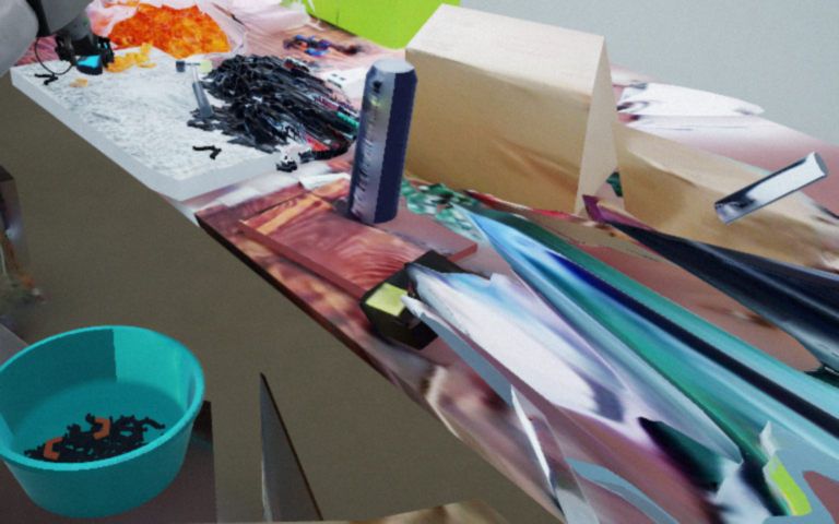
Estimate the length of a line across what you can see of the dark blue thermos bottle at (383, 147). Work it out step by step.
Real size ≈ 7.5 cm
Endpoints: (356, 143), (406, 151)
Apparent size = √((406 − 356)² + (151 − 143)²) = 51 px
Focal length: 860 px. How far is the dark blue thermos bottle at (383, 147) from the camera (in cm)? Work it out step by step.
Depth = focal length × real size ÷ apparent size = 860 × 7.5 ÷ 51 = 126.5 cm
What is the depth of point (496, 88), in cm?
136.3
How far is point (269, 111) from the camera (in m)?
1.54
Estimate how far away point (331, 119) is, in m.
1.59
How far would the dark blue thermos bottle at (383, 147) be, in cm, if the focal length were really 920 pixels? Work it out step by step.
Depth = focal length × real size ÷ apparent size = 920 × 7.5 ÷ 51 = 135.3 cm
